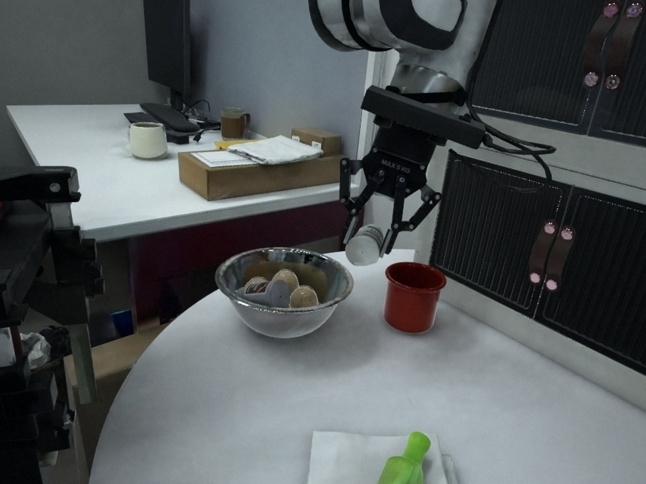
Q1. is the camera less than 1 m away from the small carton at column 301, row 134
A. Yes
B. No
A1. B

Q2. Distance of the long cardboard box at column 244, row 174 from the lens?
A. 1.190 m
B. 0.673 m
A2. A

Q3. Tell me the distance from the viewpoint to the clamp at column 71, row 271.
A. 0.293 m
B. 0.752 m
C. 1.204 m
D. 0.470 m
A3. D

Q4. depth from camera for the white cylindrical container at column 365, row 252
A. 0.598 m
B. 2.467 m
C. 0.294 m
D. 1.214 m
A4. A

